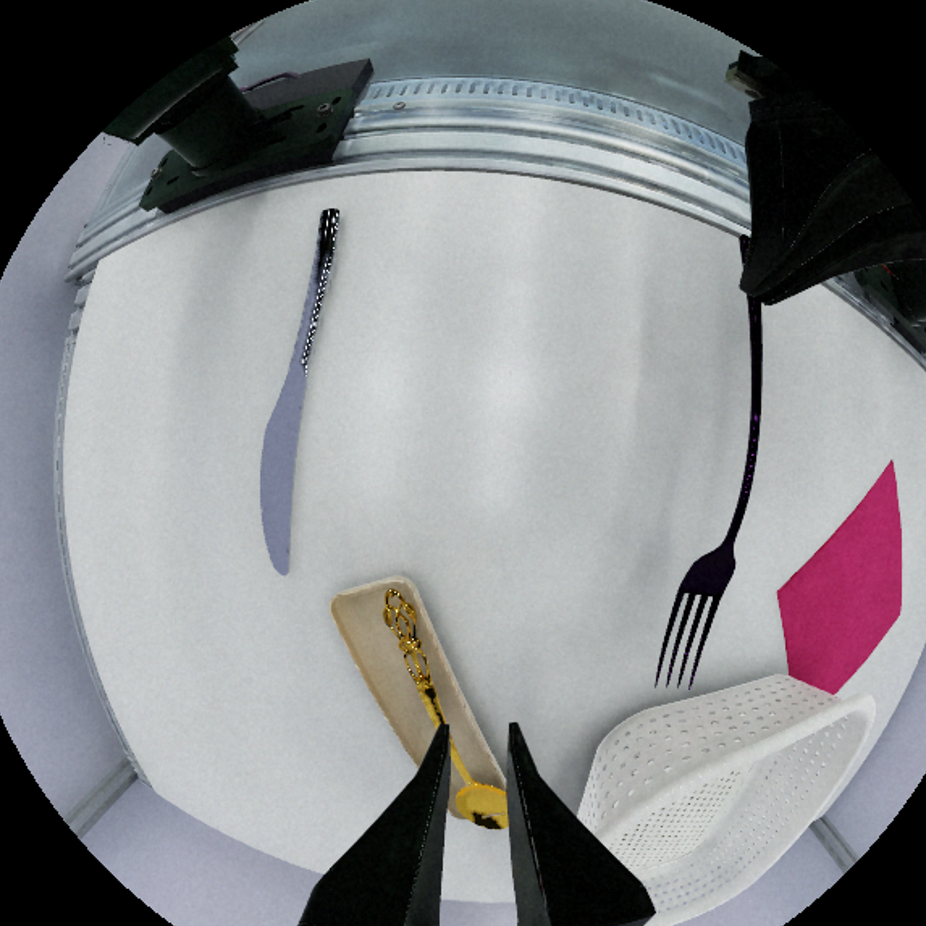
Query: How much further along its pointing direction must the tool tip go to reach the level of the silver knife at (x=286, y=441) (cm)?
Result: 7.9
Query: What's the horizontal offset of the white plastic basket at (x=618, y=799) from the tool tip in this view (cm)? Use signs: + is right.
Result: 7.3
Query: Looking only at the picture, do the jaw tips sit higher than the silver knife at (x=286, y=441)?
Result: no
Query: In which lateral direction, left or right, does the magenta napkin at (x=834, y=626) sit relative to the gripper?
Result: right
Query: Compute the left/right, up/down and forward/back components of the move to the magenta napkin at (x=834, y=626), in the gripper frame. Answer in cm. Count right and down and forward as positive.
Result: (30.4, 2.4, 7.9)
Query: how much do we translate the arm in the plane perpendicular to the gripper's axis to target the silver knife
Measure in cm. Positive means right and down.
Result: (-10.7, -11.7)
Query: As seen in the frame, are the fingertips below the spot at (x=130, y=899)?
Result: no
